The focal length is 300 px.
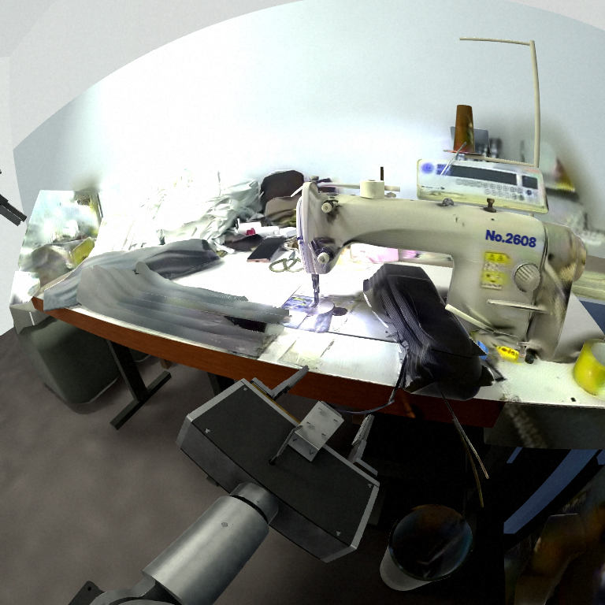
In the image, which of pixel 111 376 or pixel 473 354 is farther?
pixel 111 376

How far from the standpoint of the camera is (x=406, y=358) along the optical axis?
436 millimetres

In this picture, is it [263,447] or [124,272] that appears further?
[124,272]

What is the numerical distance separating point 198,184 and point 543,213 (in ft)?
3.618

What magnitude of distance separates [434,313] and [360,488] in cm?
32.6

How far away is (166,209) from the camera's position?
1030 mm

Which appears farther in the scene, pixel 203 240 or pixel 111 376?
pixel 111 376

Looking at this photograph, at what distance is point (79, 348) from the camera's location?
1.194 metres

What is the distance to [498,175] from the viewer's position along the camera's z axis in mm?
420

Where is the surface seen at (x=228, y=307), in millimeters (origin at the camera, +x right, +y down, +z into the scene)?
(-153, 10, 611)

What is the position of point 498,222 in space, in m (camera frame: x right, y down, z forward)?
(0.299, -0.122, 0.388)

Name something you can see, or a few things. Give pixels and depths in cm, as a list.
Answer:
- black folded fabric [431, 307]: 47.9 cm
- black phone [257, 255]: 89.4 cm
- sewing machine [489, 254]: 41.0 cm

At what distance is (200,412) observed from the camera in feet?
0.698

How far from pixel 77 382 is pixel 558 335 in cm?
178.4

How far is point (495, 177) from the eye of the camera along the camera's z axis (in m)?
0.423

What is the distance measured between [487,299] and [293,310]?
36.5 cm

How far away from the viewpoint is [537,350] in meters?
0.402

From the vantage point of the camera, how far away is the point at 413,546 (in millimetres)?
694
